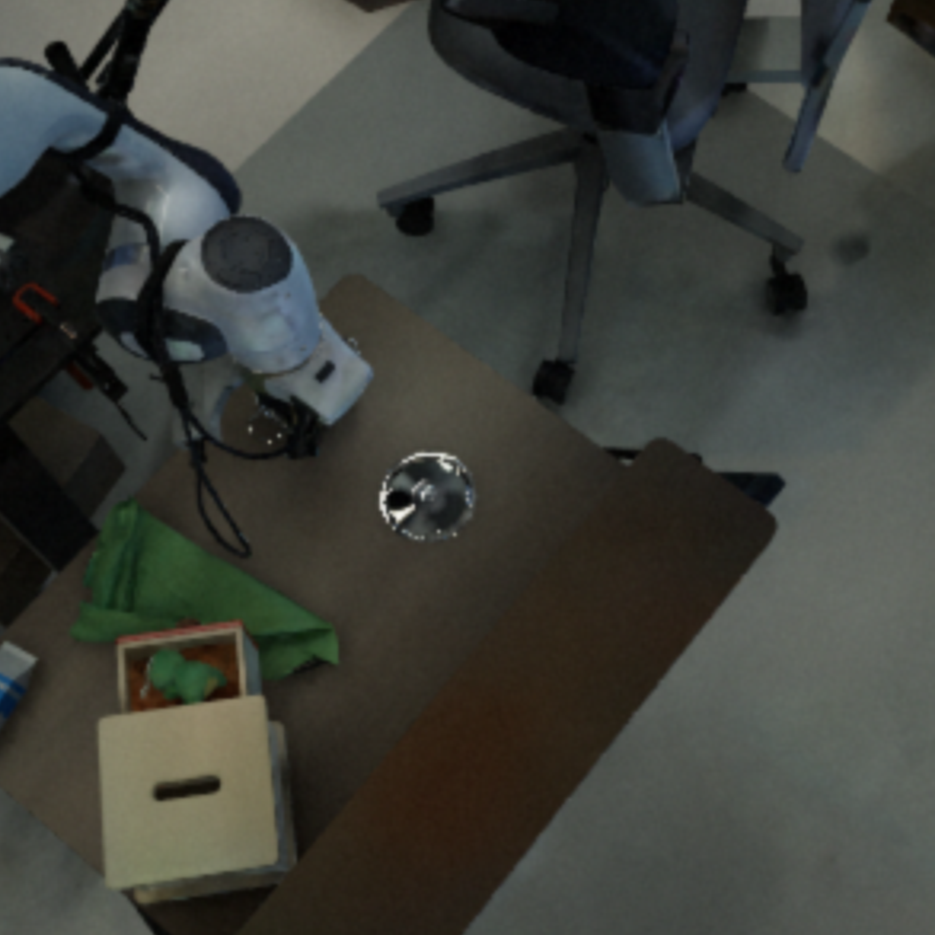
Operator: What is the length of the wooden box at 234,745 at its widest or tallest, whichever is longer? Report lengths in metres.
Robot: 0.25 meters
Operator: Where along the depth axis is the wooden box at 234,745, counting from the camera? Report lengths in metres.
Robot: 1.28 meters
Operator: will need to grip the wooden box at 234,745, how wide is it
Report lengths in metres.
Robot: 0.18 meters
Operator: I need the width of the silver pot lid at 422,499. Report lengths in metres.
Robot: 0.10 meters
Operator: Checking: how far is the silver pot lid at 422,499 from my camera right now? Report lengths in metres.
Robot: 1.47 meters
